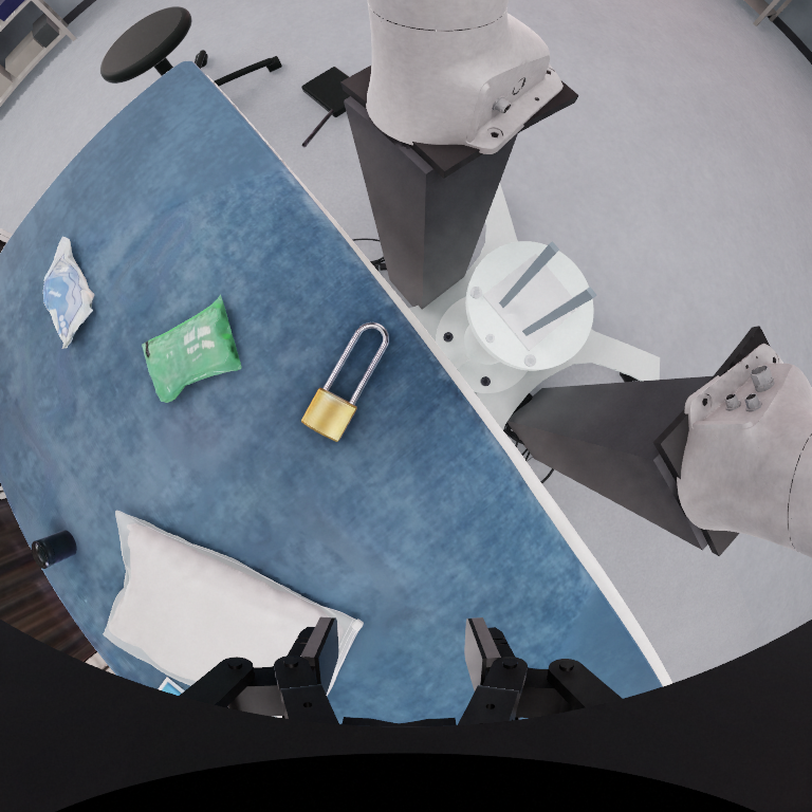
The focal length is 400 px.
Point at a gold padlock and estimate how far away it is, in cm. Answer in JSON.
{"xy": [319, 414], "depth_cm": 33.2}
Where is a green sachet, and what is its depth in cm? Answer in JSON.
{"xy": [187, 355], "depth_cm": 33.3}
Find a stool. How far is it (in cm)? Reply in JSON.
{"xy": [127, 57], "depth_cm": 62.5}
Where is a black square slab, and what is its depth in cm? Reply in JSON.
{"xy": [333, 104], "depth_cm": 102.8}
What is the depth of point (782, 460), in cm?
20.6
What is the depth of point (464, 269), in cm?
88.0
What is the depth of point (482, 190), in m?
0.483
